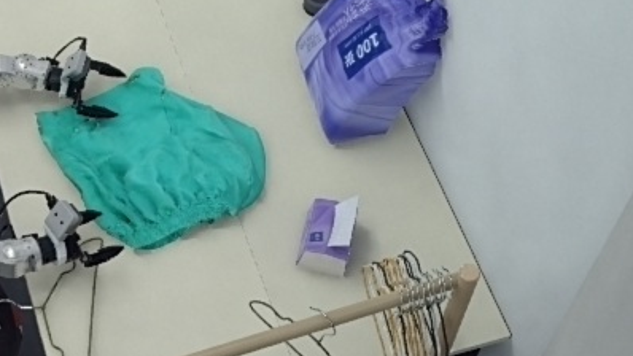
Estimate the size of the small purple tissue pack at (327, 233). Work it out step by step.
Real size ≈ 13.3 cm
Edges: (319, 271), (334, 200)
Apparent size = √((334 - 319)² + (271 - 200)²) = 73 px
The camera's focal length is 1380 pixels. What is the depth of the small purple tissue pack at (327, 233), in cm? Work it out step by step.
Depth = focal length · real size / apparent size = 1380 · 13.3 / 73 = 251.4 cm
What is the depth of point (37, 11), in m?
2.764
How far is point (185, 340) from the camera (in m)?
2.382
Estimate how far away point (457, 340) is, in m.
2.457
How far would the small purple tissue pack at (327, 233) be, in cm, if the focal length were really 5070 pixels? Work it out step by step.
Depth = focal length · real size / apparent size = 5070 · 13.3 / 73 = 923.7 cm
